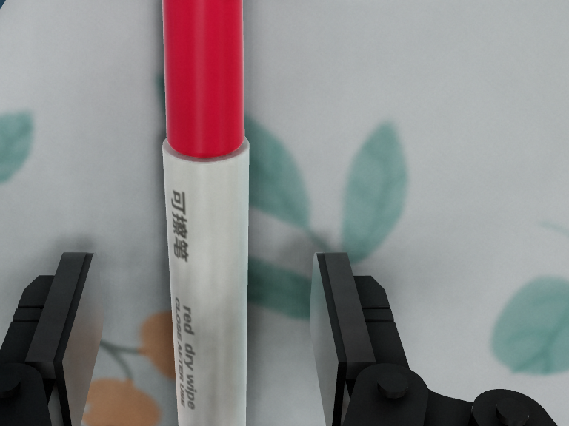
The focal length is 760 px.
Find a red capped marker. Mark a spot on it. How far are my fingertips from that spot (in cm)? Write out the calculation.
Where the fingertips would meet: pixel (205, 296), depth ≈ 16.8 cm
Red capped marker: pixel (201, 236), depth ≈ 15.5 cm
Forward = object depth - fingertip depth = 15.5 - 16.8 = -1.3 cm
Right of the fingertips ≈ 0.0 cm
Down from the fingertips ≈ -1.4 cm
Straight-line distance = sqrt(forward^2 + right^2 + down^2) = sqrt((-1.3)^2 + 0.0^2 + (-1.4)^2) = 1.9 cm
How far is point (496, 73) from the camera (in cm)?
15.7
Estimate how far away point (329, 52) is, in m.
0.154
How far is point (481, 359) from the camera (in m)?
0.197
